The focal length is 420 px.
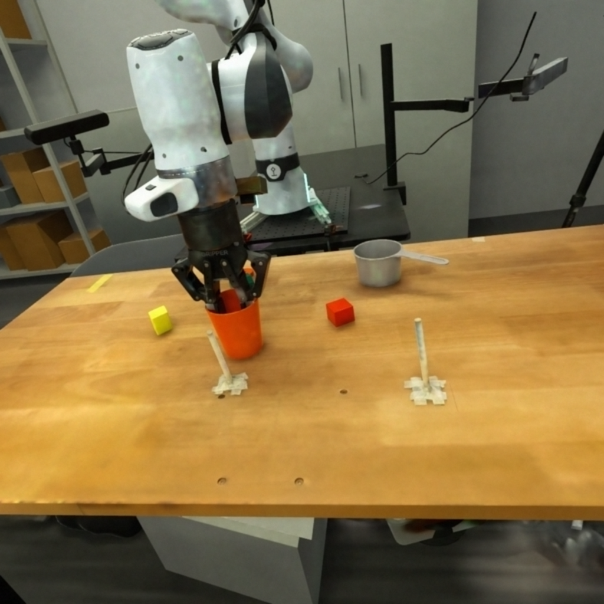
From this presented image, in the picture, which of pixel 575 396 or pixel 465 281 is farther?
pixel 465 281

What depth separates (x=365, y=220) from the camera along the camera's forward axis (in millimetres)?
1113

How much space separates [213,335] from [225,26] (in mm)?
452

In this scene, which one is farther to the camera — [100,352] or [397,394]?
[100,352]

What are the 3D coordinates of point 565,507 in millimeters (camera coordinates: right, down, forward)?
(225, 176, 358)

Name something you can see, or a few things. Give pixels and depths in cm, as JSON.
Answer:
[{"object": "wooden peg", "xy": [225, 378], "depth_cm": 57.6}, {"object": "grey pot", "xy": [379, 269], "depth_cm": 71.3}, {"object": "red cube", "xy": [339, 317], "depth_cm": 64.1}, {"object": "yellow block", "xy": [160, 318], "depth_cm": 70.2}]

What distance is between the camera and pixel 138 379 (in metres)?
0.610

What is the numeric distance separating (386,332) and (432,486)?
0.260 metres

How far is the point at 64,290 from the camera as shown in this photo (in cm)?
95.2

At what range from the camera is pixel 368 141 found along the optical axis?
223.9cm

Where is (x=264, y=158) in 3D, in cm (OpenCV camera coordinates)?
(-9.7, -37.1, 108.7)

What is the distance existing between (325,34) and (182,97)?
193.0 centimetres

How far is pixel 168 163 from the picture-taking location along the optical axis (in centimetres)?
46.3

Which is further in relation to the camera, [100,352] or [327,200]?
[327,200]

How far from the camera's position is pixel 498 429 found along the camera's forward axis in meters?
0.437

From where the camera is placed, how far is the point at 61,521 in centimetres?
120.5

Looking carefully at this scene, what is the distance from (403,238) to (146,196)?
66.7cm

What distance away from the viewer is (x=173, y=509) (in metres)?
0.423
